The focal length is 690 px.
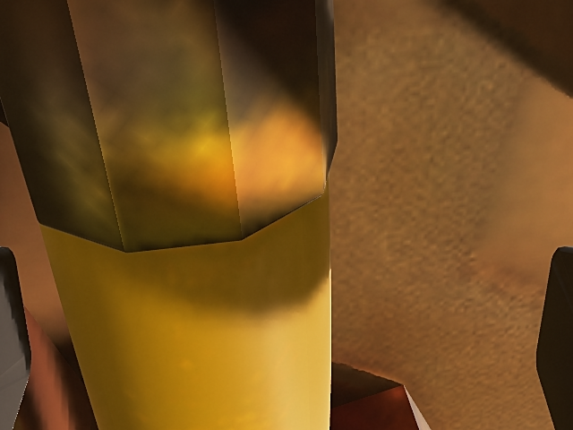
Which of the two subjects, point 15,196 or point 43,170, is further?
point 15,196

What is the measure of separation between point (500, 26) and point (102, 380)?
0.260 ft

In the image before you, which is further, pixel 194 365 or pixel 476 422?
pixel 476 422

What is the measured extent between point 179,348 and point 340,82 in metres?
0.061

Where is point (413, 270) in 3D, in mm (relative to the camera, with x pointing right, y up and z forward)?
(24, -11, 131)

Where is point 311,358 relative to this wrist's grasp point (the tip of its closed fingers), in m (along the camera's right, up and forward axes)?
(0.003, -0.005, -0.002)

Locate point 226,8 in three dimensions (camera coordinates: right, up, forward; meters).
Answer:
(-0.004, 0.014, 0.046)

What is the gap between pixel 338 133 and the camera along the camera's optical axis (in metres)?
0.113

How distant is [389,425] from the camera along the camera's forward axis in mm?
141

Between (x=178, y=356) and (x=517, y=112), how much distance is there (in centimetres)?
7.9

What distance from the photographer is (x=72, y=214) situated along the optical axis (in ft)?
0.178

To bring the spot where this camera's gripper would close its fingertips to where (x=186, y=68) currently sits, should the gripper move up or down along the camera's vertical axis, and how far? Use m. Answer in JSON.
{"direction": "up", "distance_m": 0.019}

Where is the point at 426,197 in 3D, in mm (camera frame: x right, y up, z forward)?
(25, 3, 122)

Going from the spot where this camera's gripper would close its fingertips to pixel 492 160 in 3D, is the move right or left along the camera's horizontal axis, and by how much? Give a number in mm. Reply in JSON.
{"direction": "right", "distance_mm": 36}

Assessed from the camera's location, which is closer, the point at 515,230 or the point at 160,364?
the point at 160,364

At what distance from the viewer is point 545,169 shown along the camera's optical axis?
12.2cm

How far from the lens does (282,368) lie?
66 millimetres

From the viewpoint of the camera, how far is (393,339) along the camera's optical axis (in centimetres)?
14.1

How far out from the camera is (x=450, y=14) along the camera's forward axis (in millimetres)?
105

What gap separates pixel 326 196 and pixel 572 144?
7.4 centimetres

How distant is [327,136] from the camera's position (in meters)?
0.060

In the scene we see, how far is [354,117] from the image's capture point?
112mm

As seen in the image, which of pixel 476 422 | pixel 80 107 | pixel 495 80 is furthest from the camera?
pixel 476 422

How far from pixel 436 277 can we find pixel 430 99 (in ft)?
0.124

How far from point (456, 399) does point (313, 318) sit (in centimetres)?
9.8

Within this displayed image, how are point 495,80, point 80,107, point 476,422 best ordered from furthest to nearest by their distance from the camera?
point 476,422 → point 495,80 → point 80,107

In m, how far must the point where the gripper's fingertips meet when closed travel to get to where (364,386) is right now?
0.083
